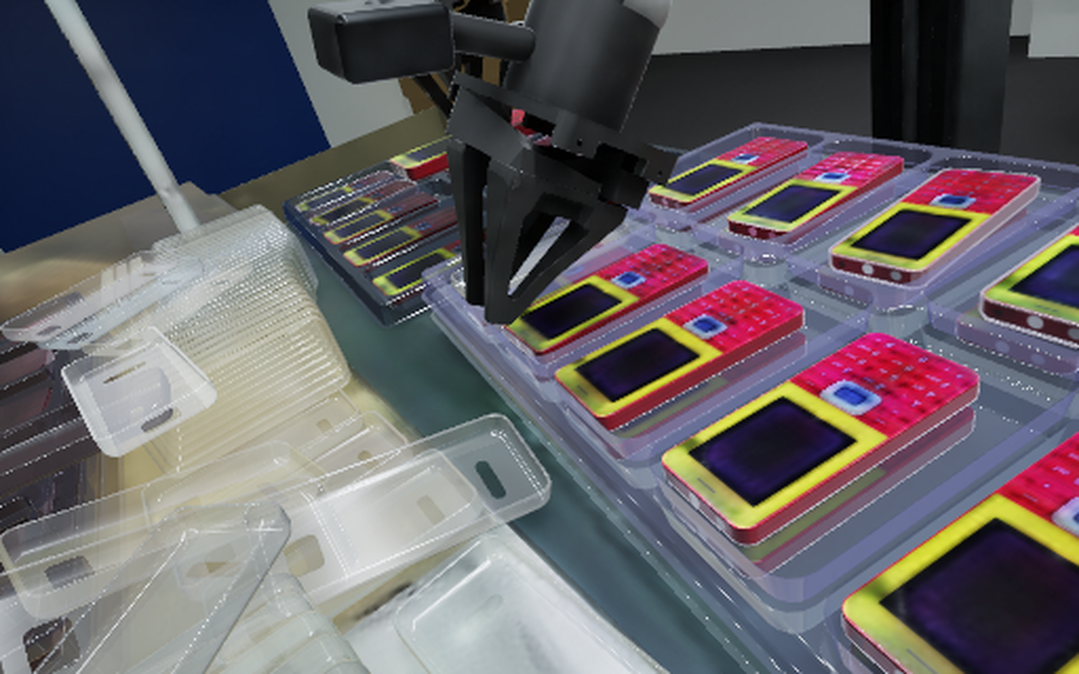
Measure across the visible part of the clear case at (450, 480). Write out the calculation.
Physical span ~ 10.2 cm
Opposite edges: (318, 539), (528, 446)
Span in the image = sqrt((528 - 318)**2 + (539 - 446)**2) = 230 px
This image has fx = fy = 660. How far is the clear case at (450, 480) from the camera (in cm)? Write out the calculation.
Distance from the camera = focal length * physical span / span in the image = 660 * 10.2 / 230 = 29.3 cm
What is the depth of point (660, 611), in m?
0.246
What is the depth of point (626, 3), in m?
0.273
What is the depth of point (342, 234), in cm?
69.3
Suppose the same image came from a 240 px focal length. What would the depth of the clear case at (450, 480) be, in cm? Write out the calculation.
Distance from the camera = focal length * physical span / span in the image = 240 * 10.2 / 230 = 10.6 cm
